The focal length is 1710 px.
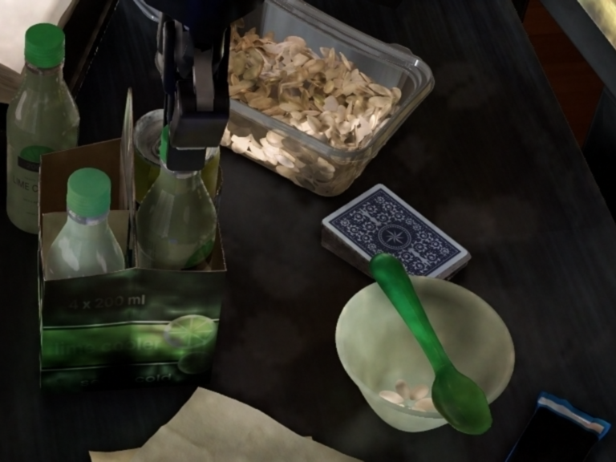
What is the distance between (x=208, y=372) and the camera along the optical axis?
1110mm

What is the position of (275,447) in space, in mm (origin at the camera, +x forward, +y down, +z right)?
(1085, 137, -21)

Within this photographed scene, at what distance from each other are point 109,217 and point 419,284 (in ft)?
0.685

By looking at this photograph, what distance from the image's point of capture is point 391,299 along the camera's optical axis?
1.095 meters

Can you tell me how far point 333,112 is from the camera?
1239 mm

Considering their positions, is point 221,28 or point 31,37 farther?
point 31,37

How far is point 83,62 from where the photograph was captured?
126.0 centimetres

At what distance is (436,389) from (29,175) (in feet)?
1.033

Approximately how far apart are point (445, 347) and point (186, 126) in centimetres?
31.3

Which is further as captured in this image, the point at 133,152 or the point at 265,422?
the point at 265,422

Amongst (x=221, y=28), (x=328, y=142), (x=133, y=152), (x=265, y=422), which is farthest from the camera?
(x=328, y=142)

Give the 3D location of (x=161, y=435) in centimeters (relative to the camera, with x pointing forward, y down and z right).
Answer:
(107.5, 12.9, -9.2)

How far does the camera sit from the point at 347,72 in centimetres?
127.1

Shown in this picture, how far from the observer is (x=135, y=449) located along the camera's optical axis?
107.1 cm

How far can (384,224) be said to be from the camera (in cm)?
122.0

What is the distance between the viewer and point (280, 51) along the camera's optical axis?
1298 mm

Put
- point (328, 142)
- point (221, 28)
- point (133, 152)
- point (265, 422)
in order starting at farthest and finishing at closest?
point (328, 142) > point (265, 422) > point (133, 152) > point (221, 28)

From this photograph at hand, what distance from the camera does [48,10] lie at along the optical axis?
1.235 m

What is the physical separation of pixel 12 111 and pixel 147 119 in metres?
0.107

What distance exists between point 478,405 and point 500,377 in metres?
0.041

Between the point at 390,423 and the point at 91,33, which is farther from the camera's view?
the point at 91,33

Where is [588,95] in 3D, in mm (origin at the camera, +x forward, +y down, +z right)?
(2511, -200, 412)

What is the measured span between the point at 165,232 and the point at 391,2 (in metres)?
0.237
